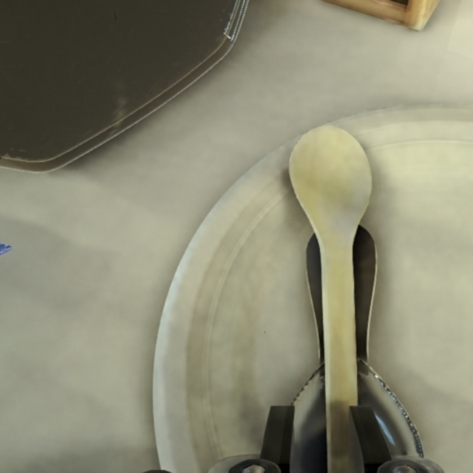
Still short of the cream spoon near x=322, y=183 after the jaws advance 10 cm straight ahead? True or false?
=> false
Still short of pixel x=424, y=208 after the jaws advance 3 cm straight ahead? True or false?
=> true
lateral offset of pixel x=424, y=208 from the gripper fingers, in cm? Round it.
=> 5 cm to the right to line up with pixel x=424, y=208.
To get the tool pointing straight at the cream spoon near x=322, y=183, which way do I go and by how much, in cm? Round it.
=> Shift 0 cm to the right and 8 cm up.
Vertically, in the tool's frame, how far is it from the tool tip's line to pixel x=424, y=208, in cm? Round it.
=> Nudge it 7 cm up.
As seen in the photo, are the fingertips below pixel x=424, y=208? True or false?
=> True.
